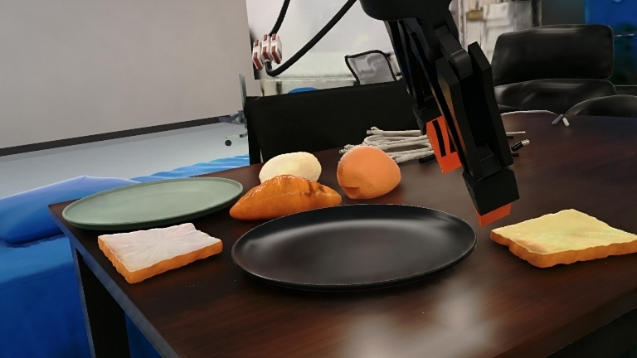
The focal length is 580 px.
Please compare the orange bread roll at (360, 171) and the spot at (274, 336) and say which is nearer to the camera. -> spot at (274, 336)
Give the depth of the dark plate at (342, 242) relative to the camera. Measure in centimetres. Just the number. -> 63.9
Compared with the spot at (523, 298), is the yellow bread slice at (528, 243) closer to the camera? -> nope
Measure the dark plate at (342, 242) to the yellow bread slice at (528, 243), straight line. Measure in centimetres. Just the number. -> 19.4
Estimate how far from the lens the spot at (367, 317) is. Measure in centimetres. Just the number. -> 46.7
